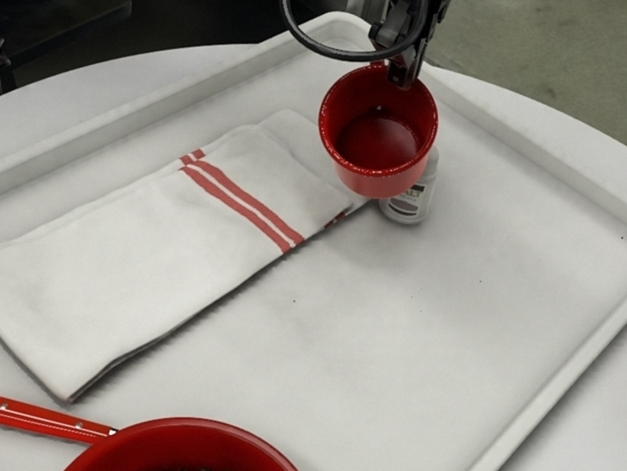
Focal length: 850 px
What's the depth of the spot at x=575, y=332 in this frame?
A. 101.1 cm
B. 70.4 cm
B.

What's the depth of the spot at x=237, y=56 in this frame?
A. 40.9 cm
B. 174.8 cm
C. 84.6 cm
C.

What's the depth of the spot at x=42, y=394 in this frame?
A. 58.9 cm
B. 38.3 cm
A.

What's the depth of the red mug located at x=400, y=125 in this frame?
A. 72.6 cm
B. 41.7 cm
A.

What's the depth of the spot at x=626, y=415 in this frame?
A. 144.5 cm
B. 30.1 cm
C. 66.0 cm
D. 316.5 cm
C.

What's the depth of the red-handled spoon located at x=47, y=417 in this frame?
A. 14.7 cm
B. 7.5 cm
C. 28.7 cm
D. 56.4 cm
D.

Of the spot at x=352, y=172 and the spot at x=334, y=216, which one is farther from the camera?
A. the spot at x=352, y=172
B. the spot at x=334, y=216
B.

